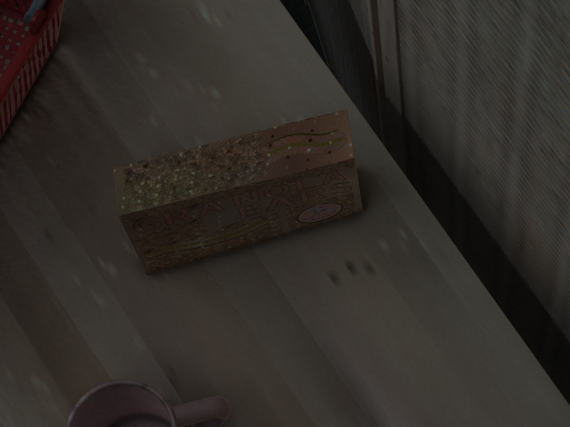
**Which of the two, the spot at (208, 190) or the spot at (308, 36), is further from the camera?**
The spot at (308, 36)

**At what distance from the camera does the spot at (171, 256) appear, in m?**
1.49 meters

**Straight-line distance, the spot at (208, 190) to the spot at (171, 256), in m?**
0.11 meters

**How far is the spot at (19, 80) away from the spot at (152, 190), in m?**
0.21 meters

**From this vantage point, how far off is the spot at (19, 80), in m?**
1.56 meters

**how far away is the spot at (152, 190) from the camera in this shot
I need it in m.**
1.40 meters

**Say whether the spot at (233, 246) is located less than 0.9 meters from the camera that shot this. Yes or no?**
No

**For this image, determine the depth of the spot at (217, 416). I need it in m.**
1.39 meters

